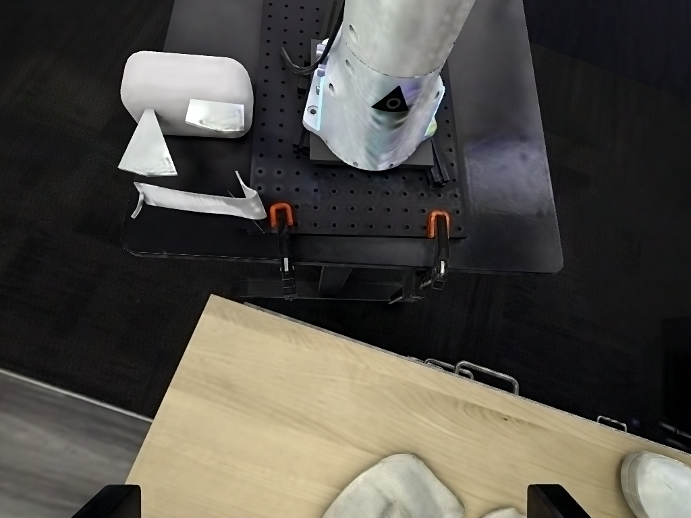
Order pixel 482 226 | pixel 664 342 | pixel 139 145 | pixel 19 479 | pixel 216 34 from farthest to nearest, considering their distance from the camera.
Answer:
pixel 664 342
pixel 19 479
pixel 216 34
pixel 482 226
pixel 139 145

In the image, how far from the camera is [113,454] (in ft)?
3.49

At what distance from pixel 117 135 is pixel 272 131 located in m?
1.28

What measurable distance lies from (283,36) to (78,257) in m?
1.19

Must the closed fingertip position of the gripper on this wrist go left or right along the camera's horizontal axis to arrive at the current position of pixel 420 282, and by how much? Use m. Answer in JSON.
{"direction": "right", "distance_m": 0.113}

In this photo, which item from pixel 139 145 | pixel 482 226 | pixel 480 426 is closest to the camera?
pixel 139 145

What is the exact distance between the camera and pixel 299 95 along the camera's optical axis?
1.604 ft

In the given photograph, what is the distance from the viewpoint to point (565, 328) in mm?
1371

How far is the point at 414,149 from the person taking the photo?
451mm

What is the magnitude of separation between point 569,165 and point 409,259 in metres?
1.61

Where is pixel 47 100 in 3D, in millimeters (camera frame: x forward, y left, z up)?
(1368, 1253, 665)

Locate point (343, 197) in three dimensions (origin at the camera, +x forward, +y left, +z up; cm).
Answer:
(45.2, 0.3, 8.5)

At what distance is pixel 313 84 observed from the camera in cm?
45.2

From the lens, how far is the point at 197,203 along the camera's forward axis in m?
0.37

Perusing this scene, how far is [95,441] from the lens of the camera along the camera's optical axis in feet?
3.50

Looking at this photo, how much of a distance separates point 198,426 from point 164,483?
59mm

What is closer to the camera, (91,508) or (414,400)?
(91,508)

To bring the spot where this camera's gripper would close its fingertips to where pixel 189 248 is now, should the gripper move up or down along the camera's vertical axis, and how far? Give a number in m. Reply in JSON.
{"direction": "up", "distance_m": 0.073}

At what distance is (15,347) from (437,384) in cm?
144.4

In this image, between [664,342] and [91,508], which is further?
[664,342]

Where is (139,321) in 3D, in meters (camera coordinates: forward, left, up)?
(1.181, 0.748, -0.227)

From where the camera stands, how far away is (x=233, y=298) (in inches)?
48.89

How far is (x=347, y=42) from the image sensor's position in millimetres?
308

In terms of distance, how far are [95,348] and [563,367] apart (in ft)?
5.83

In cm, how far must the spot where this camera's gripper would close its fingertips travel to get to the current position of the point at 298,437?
30.7

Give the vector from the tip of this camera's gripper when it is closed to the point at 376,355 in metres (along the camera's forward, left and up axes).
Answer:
(0.304, -0.040, -0.057)

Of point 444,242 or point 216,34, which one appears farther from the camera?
point 216,34
